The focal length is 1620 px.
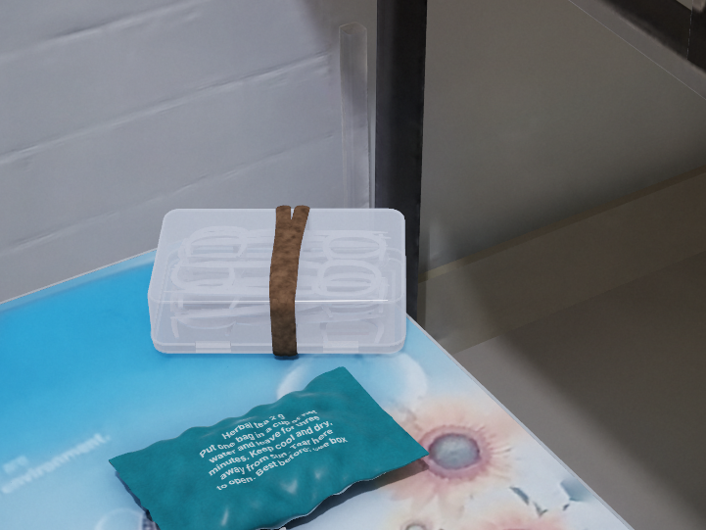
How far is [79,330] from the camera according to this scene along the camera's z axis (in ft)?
1.84

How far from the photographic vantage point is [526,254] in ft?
4.49

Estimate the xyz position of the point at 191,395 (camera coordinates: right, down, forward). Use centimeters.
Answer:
(-5.3, 4.3, 53.2)

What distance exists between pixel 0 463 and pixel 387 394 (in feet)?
0.41

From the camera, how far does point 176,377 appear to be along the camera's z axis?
539 millimetres

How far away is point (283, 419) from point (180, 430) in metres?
0.04

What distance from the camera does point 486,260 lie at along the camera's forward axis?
1.34 metres

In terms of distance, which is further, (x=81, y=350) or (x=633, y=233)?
(x=633, y=233)

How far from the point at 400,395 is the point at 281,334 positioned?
44 millimetres

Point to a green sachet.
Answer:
(225, 499)

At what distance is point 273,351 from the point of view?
541 mm

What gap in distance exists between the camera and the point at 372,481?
0.50 metres

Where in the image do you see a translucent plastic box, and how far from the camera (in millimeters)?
[216, 264], 547 millimeters

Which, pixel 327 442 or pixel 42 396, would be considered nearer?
pixel 327 442

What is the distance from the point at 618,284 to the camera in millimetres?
1455

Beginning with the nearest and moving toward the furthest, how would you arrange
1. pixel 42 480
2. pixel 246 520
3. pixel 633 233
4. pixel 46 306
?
1. pixel 246 520
2. pixel 42 480
3. pixel 46 306
4. pixel 633 233

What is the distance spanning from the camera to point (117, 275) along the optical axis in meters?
0.59

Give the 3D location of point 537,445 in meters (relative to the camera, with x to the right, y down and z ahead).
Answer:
(0.058, 0.057, 0.509)

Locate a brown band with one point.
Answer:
(286, 229)

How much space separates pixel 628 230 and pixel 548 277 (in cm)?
8.7
